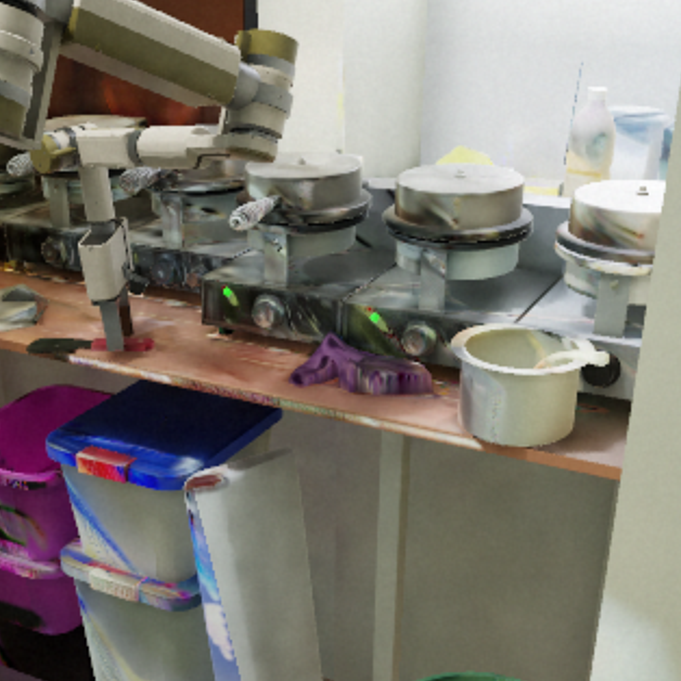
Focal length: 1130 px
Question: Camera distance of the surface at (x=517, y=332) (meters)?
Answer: 1.57 meters.

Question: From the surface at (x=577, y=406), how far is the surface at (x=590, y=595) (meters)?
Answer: 0.76 meters.

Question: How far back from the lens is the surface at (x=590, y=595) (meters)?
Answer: 2.21 meters.

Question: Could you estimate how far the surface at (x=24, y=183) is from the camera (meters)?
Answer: 2.21 meters.

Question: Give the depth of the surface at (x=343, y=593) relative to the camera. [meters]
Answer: 2.48 meters.

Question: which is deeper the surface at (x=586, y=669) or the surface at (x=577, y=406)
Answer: The surface at (x=586, y=669).

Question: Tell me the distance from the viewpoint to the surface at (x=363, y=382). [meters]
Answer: 1.63 meters.

